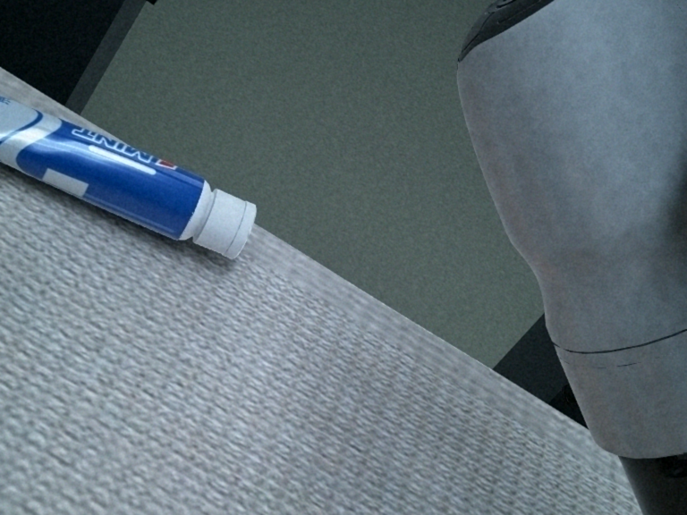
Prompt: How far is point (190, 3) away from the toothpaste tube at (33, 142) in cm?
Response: 164 centimeters

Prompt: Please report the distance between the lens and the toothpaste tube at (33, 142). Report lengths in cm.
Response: 74 centimeters

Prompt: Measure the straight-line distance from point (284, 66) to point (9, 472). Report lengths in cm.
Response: 177 centimeters

